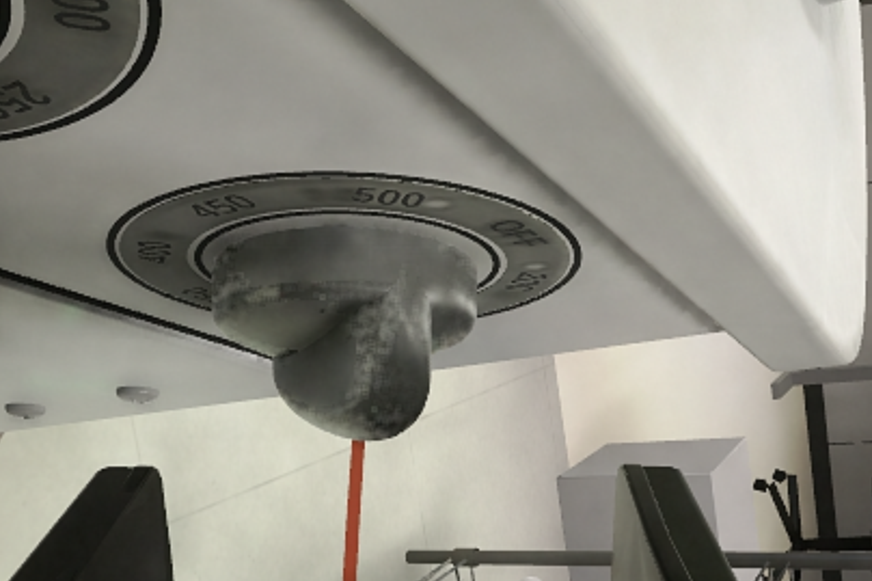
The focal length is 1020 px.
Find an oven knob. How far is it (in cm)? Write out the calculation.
Position in the image: (359, 350)
Endpoints: (222, 333), (470, 333)
Size in the image = 470 − 222 = 248 px
Actual size ≈ 3.1 cm
Depth = focal length × actual size / size in the image = 1020 × 3.1 / 248 = 12.8 cm
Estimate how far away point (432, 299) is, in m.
0.119
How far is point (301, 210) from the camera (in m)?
0.111
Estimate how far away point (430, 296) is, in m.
0.119
